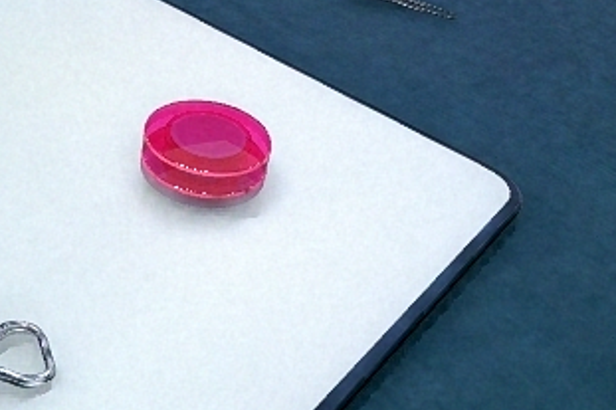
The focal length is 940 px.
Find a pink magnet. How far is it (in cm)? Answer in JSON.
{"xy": [205, 131], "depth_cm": 22.0}
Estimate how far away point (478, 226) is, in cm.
23.8
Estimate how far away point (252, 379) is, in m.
0.183
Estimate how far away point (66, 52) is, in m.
0.264
